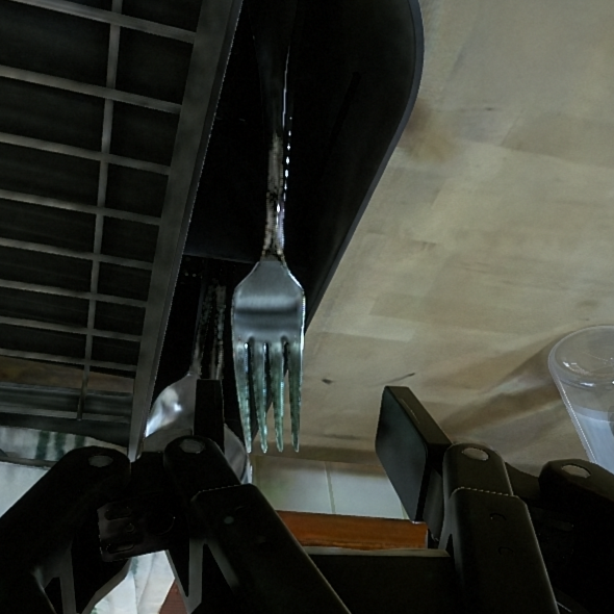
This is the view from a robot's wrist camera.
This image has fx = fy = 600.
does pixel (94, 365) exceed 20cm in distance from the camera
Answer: yep
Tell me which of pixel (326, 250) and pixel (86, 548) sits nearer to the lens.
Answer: From the camera's viewpoint, the closer of pixel (326, 250) and pixel (86, 548) is pixel (86, 548).
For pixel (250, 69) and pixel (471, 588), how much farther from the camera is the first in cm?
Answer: The distance from the camera to pixel (250, 69) exceeds that to pixel (471, 588) by 17.4cm.
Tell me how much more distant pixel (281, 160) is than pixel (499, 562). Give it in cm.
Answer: Relative to pixel (499, 562), pixel (281, 160) is further back by 11.6cm.
